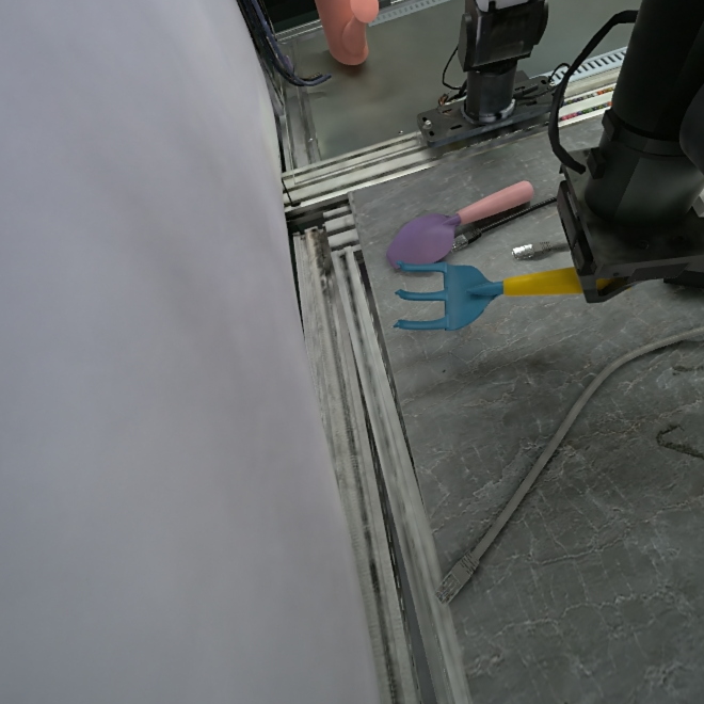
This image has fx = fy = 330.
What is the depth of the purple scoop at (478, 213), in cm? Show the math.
Physical size ≈ 19.6 cm
Edges: (387, 259), (532, 187)
Apparent size = sqrt((532 - 387)^2 + (259 - 187)^2) = 162 px
Depth = focal length * physical size / apparent size = 330 * 19.6 / 162 = 39.9 cm
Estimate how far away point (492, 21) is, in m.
0.333
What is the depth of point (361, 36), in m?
0.551
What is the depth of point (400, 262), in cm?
31.9
